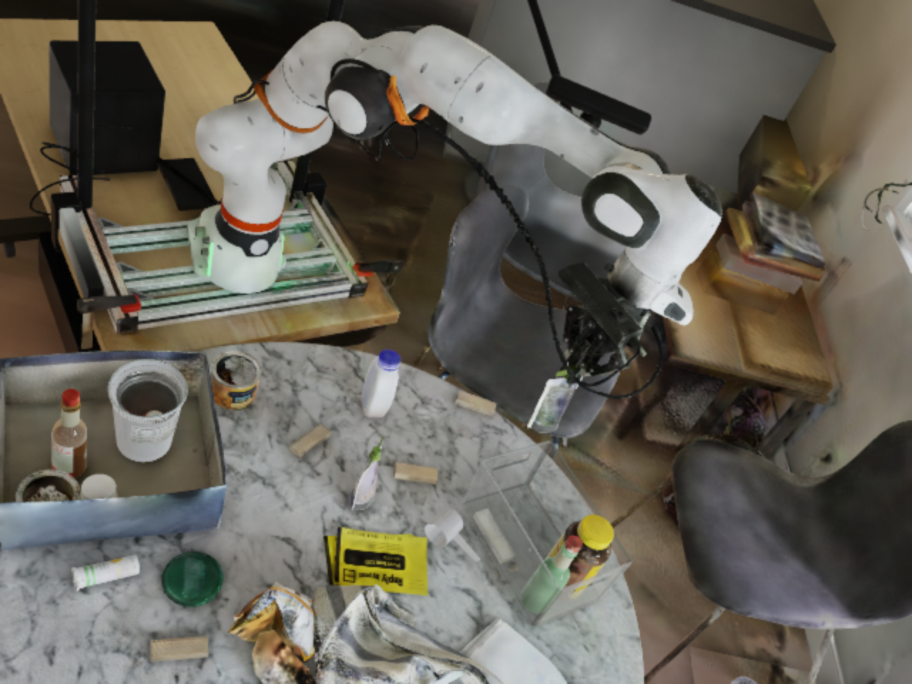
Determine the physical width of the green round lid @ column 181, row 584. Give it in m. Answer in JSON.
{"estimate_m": 0.09}
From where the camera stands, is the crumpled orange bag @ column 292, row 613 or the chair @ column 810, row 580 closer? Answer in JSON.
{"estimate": "crumpled orange bag"}
